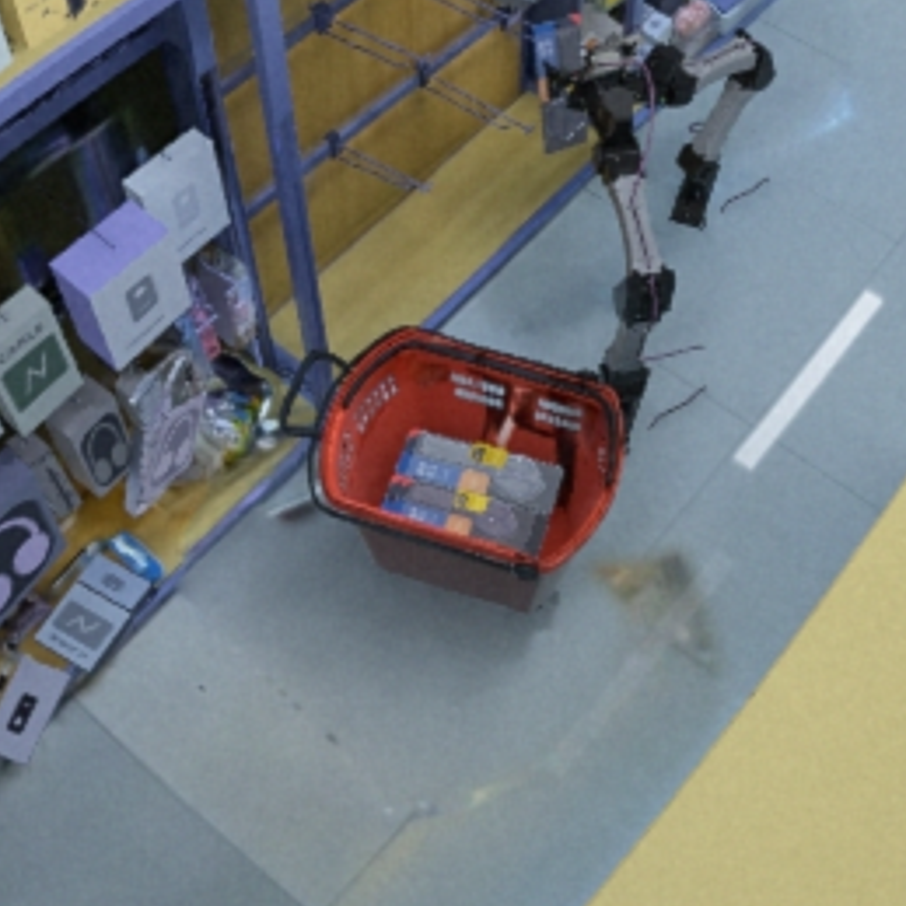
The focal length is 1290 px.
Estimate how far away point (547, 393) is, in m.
2.221
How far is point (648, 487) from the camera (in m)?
2.517
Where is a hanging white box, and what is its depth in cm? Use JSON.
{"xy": [166, 194], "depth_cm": 189.7}
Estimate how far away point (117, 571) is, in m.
2.254
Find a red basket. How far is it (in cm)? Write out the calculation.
Pixel: (501, 425)
Opposite edges: (410, 576), (480, 346)
Span in pixels = √((480 − 410)² + (576 − 346)²) = 240 px
Real span ≈ 44.1 cm
Depth = focal length × real span ÷ span in pixels = 1290 × 44.1 ÷ 240 = 237.0 cm
